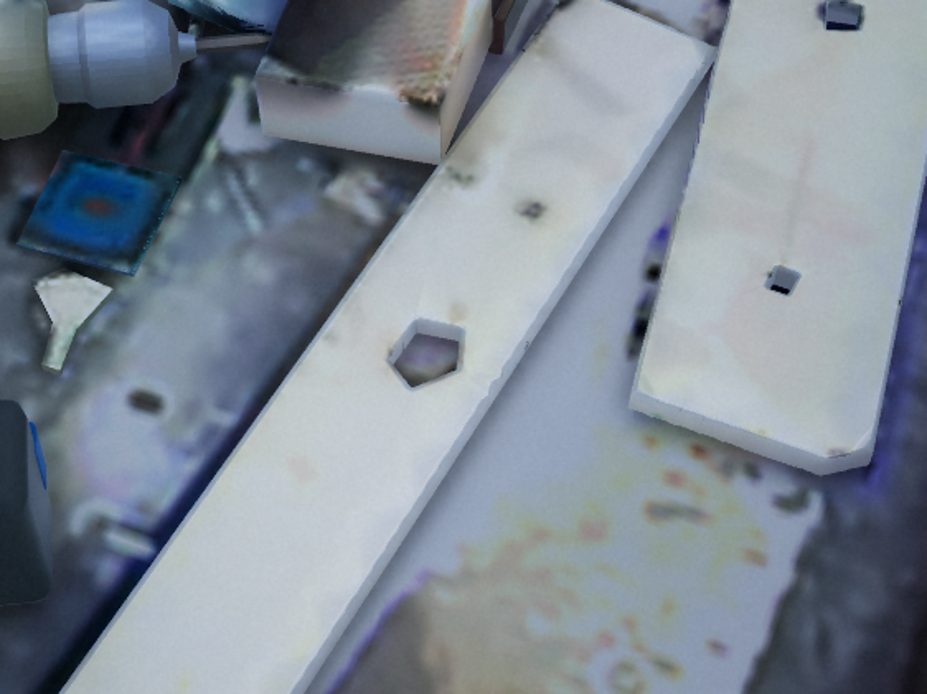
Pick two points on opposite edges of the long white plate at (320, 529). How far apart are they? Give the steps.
True size: about 6.5 cm
Edge pixels: (325, 324), (473, 430)
Apparent size = sqrt((473 - 325)^2 + (430 - 324)^2) = 182 px
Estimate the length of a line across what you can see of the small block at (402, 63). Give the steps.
True size: about 7.8 cm
Edge pixels: (274, 31), (474, 81)
Apparent size = sqrt((474 - 274)^2 + (81 - 31)^2) = 206 px
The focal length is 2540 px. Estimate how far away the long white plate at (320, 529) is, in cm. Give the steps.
Depth = focal length * true size / apparent size = 2540 * 6.5 / 182 = 90.7 cm
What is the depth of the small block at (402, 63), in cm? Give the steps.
Depth = focal length * true size / apparent size = 2540 * 7.8 / 206 = 96.2 cm
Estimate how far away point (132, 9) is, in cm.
92.6
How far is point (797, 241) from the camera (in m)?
0.906
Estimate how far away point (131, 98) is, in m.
0.930
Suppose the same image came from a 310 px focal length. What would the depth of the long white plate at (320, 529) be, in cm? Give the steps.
Depth = focal length * true size / apparent size = 310 * 6.5 / 182 = 11.1 cm
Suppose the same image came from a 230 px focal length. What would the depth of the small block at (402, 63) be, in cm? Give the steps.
Depth = focal length * true size / apparent size = 230 * 7.8 / 206 = 8.7 cm
